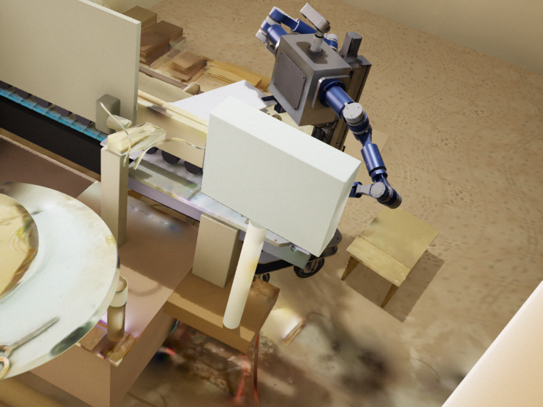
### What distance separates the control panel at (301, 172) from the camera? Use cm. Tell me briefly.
Estimated at 158 centimeters.

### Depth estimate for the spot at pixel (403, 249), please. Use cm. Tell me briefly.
Depth: 313 centimeters.

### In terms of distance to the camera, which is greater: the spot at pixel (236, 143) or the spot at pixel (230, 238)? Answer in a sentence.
The more distant is the spot at pixel (230, 238).

